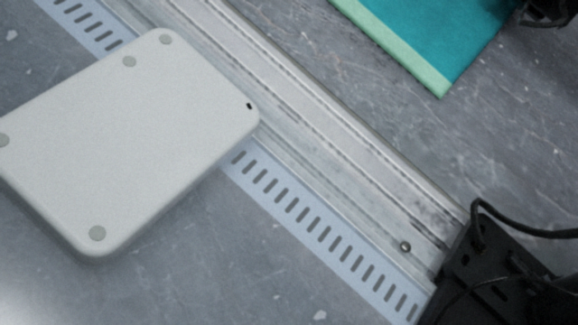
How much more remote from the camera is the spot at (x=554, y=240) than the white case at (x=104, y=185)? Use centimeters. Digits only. 16.1
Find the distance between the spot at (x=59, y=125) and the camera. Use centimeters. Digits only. 33.0
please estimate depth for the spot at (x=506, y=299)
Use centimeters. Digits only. 40.1
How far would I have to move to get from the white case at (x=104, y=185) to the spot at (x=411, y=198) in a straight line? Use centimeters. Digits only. 25.0
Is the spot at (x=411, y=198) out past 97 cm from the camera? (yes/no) No.
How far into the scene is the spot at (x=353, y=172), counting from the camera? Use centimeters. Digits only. 44.7
